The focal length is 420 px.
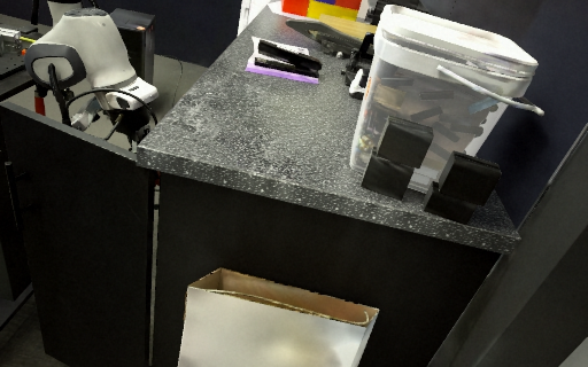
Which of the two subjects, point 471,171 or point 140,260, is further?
point 140,260

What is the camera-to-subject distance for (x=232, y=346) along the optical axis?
765 millimetres

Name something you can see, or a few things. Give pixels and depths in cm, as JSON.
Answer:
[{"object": "black stapler", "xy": [265, 47], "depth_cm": 102.7}, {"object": "black block", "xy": [464, 171], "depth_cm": 62.1}, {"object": "black panel", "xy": [71, 186], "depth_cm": 76.5}, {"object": "paper trimmer", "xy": [334, 39], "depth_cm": 125.6}]

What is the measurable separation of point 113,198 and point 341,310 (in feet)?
1.51

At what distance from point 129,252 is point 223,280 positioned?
18.5 centimetres

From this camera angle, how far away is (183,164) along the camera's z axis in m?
0.66

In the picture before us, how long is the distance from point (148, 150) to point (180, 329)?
44.4cm

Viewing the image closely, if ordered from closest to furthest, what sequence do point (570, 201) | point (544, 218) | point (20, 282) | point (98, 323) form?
point (570, 201) → point (544, 218) → point (98, 323) → point (20, 282)

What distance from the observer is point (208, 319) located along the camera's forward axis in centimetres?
74.5

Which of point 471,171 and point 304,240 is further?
point 304,240

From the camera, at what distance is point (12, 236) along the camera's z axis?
114.4 cm

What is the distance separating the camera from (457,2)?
127.5cm

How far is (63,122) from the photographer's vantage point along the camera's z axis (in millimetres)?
758

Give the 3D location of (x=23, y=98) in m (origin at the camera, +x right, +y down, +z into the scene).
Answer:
(-1.516, -0.480, 2.368)

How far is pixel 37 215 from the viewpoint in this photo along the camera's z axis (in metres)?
0.84

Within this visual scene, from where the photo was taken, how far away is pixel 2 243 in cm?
111.3

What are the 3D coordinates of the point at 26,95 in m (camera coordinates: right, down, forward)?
(-1.515, -0.498, 2.396)

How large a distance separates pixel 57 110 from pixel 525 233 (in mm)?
2413
